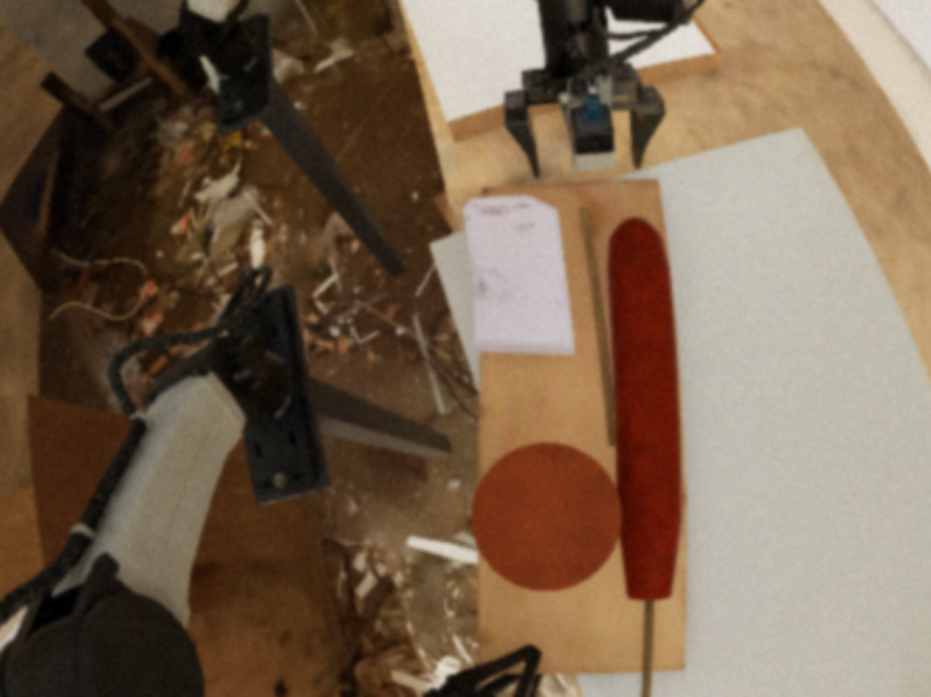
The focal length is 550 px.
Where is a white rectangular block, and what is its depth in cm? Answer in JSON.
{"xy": [510, 314], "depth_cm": 45.6}
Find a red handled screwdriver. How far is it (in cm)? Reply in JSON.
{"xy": [641, 345], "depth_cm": 41.3}
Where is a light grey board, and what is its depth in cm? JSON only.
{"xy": [884, 610], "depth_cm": 39.8}
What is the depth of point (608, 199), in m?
0.498
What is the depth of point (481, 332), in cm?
45.6
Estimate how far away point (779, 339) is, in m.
0.462
